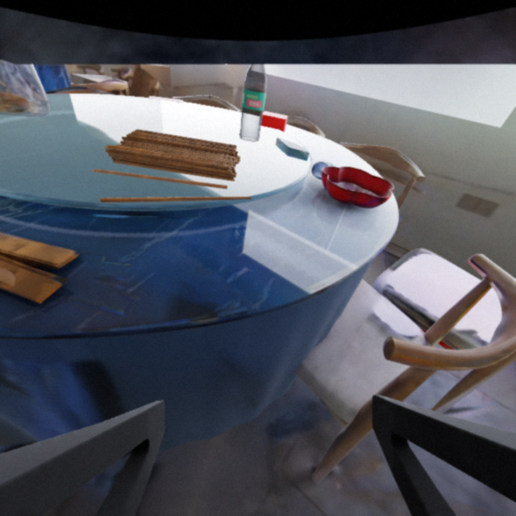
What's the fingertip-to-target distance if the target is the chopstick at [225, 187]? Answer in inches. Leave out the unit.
17.1
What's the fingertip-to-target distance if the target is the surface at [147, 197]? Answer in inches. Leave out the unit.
15.2
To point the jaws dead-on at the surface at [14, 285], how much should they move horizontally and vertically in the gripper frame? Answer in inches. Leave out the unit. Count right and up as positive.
-11.0, 1.3
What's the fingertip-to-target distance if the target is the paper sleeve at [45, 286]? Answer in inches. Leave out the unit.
11.8
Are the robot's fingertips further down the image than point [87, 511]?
no
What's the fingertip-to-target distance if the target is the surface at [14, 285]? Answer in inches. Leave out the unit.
12.9
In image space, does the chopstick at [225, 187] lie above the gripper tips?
yes
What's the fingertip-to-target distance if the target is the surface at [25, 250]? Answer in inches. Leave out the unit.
14.6
